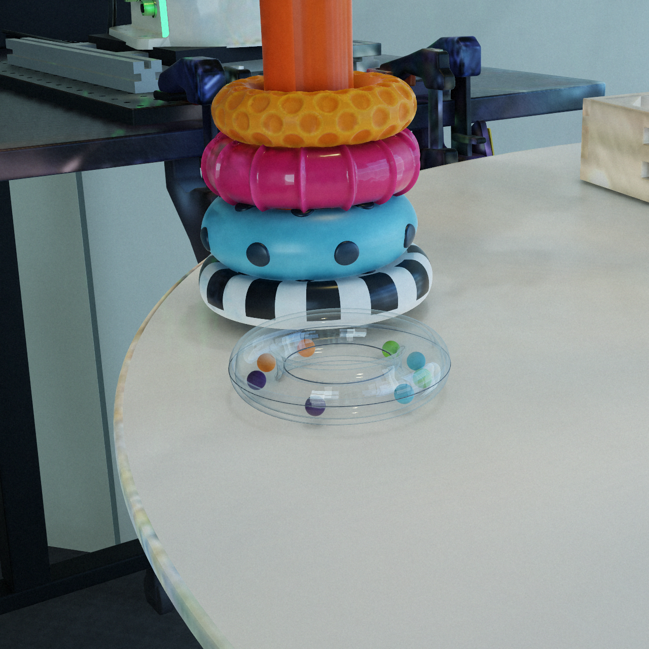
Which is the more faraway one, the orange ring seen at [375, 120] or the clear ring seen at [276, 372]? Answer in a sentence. Ranking the orange ring seen at [375, 120] and the clear ring seen at [276, 372] by depth, the farther comes out as the orange ring.
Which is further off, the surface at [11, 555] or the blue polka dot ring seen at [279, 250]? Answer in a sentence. Between the surface at [11, 555] and the blue polka dot ring seen at [279, 250], the greater distance from the camera belongs to the surface at [11, 555].
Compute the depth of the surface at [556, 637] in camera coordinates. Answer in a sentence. The distance from the camera to the surface at [556, 637] is 0.295 m.
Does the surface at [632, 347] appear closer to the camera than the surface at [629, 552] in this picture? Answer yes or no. no
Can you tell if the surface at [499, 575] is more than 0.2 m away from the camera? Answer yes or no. yes
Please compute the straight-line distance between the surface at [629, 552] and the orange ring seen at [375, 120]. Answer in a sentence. The Euclidean distance from the surface at [629, 552] to the orange ring seen at [375, 120] measures 0.219 m.
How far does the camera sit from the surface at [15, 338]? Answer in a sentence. In this image, the depth of the surface at [15, 338] is roughly 1.910 m.
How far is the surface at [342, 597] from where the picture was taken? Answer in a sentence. The camera sees the surface at [342, 597] at a depth of 0.315 m.
